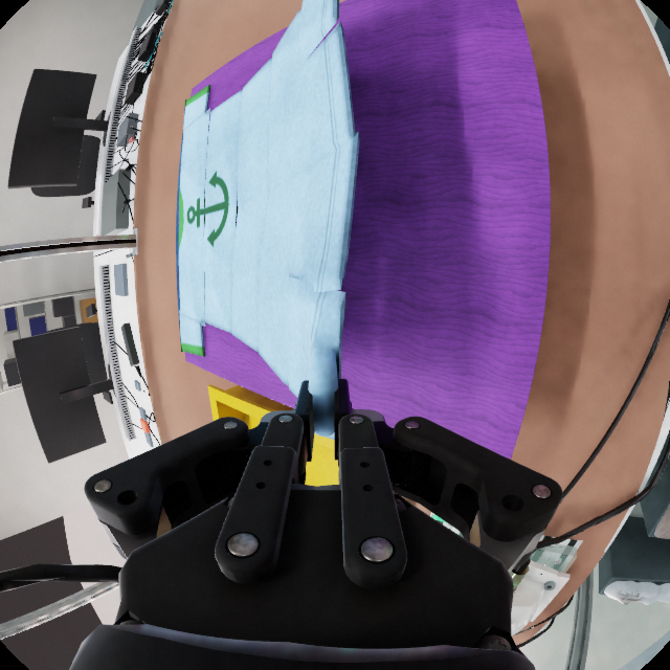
I want to know how far point (456,625) is from the camera. (Unit: cm)
3

Tell me if point (481,112) is nearer to the camera than 10 centimetres.
nope

How far is point (429,134) from where the picture was taken in cm?
20

Give me the depth of point (631,168). (Unit: cm)
17

I want to know how far point (181,191) is from the camera. (Unit: cm)
40

Point (349,506) or point (522,302): which one is nearer the camera?
point (349,506)

